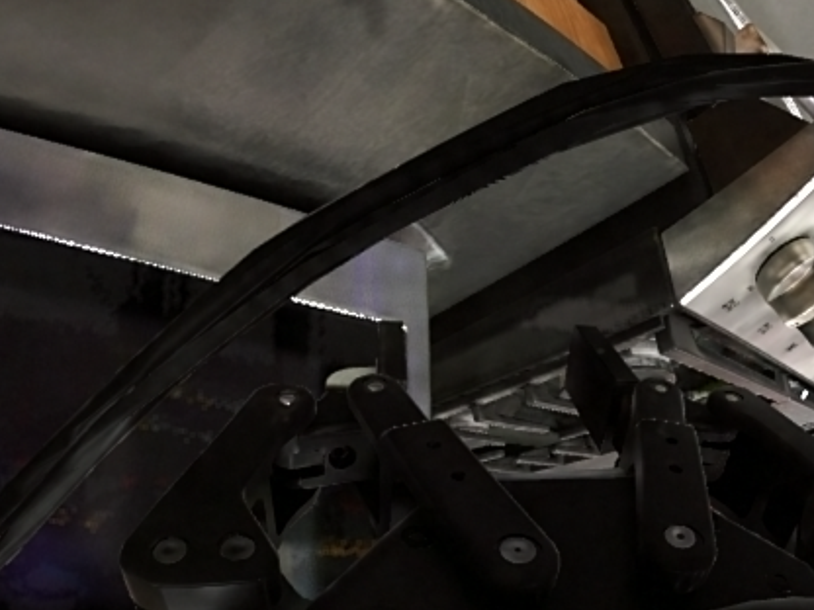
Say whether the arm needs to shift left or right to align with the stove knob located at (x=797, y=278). right
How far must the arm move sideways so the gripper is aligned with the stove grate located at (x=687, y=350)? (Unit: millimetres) right by 161 millimetres
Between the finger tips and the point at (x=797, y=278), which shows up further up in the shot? the point at (x=797, y=278)
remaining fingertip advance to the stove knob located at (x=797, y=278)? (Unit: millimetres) around 114 millimetres
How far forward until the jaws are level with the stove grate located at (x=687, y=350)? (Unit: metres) around 0.141 metres
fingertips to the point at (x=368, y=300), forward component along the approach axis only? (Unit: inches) around 6.0 inches
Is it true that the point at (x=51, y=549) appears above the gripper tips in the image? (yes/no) no
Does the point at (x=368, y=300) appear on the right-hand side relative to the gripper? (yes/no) no
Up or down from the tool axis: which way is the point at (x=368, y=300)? down
